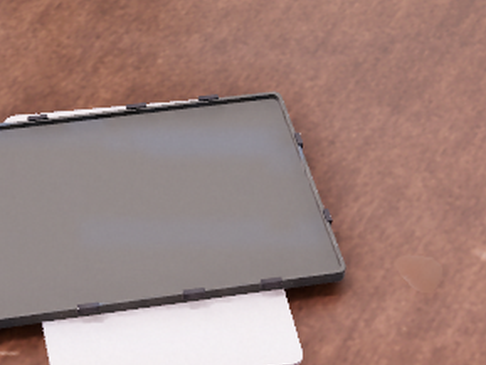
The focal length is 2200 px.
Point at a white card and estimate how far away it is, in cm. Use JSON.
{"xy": [202, 342], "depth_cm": 48.7}
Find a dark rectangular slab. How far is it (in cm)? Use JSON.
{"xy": [93, 221], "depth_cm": 50.6}
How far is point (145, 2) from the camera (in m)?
0.567
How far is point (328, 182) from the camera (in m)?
0.528
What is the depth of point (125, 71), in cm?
54.8
